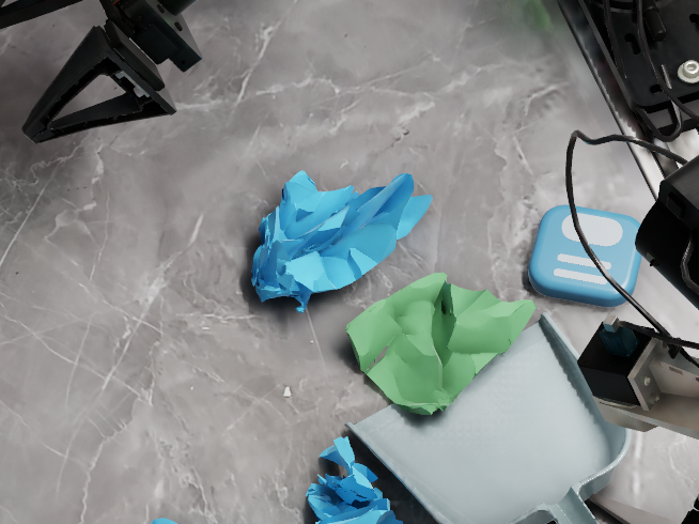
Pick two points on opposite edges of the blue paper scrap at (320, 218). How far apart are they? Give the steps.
Physical span ~ 6.9 cm
Endpoints: (287, 181), (366, 271)
Apparent span = sqrt((366 - 287)**2 + (271 - 181)**2) = 120 px
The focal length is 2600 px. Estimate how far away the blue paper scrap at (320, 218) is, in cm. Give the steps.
Depth = focal length * physical span / apparent span = 2600 * 6.9 / 120 = 149.5 cm
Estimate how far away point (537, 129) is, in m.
1.519
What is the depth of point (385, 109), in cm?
153.8
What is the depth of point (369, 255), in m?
1.457
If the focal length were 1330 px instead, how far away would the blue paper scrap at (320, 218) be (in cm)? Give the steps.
Depth = focal length * physical span / apparent span = 1330 * 6.9 / 120 = 76.5 cm
